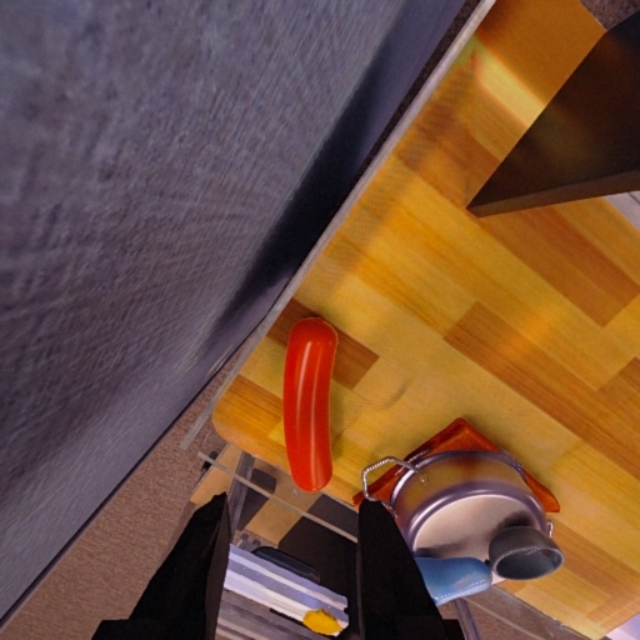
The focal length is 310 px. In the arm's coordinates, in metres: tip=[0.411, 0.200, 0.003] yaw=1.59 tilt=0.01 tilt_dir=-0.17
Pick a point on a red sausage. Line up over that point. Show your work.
Red sausage: pixel (314, 423)
Going straight down, the gripper lands at: (301, 423)
Gap right in the image ≈ 0.007 m
Gap up in the image ≈ 0.000 m
Image right, in the arm's axes = (cos(yaw), sin(yaw)) = (cos(1.59), sin(1.59)) = (-0.019, 1.000)
Image up, in the arm's axes = (-sin(yaw), cos(yaw)) = (-1.000, -0.019)
Move = gap right × image right + gap up × image up = 0.007 × (-0.019, 1.000) + 0.000 × (-1.000, -0.019) = (0.000, 0.007) m
Goal = tip + move = (0.411, 0.200) + (0.000, 0.007) = (0.411, 0.207) m
Length of the move = √(0.000² + 0.007²) = 0.007 m
Lined up before moving (within 0.02 m)? 0.007 < 0.02, so yes
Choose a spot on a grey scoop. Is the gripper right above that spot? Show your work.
Grey scoop: pixel (510, 559)
Going straight down, the gripper lands at: (301, 423)
Gap right in the image ≈ 0.121 m
Gap up in the image ≈ -0.082 m
Image right, in the arm's axes = (cos(yaw), sin(yaw)) = (cos(1.59), sin(1.59)) = (-0.019, 1.000)
Image up, in the arm's axes = (-sin(yaw), cos(yaw)) = (-1.000, -0.019)
Move = gap right × image right + gap up × image up = 0.121 × (-0.019, 1.000) + (-0.082) × (-1.000, -0.019) = (0.080, 0.123) m
Goal = tip + move = (0.411, 0.200) + (0.080, 0.123) = (0.491, 0.323) m
Length of the move = √(0.080² + 0.123²) = 0.147 m
Lined up (within 0.02 m)? 0.147 ≥ 0.02, so no
